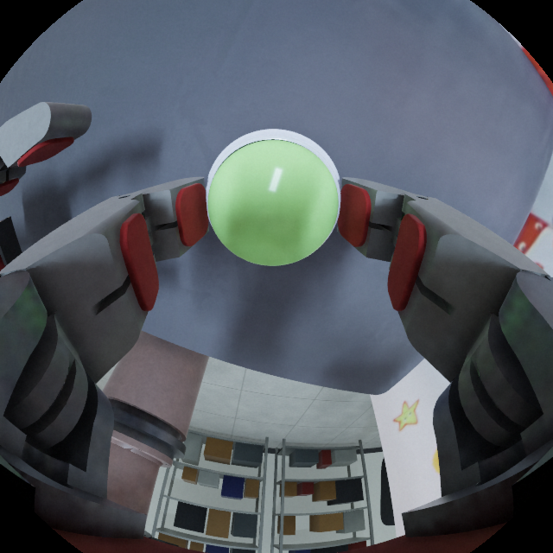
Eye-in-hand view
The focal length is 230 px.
What's the distance from my viewpoint to the point at (161, 249)?
A) 224 mm
B) 103 mm
C) 152 mm
D) 331 mm
-> B
Compute the depth of the point at (177, 212) in camera coordinates.
A) 70 mm
B) 99 mm
-> B
Give me the range from the camera to the point at (301, 183).
A) 75 mm
B) 106 mm
C) 151 mm
D) 53 mm
-> B
How far away from the viewer does the point at (332, 182) sit?
A) 110 mm
B) 237 mm
-> A
Taking depth into account, what's the distance between the point at (177, 212) and the point at (89, 111)?
A) 151 mm
B) 267 mm
C) 85 mm
D) 48 mm
-> C
Say the depth of the point at (89, 111).
A) 34 mm
B) 73 mm
C) 157 mm
D) 338 mm
-> B
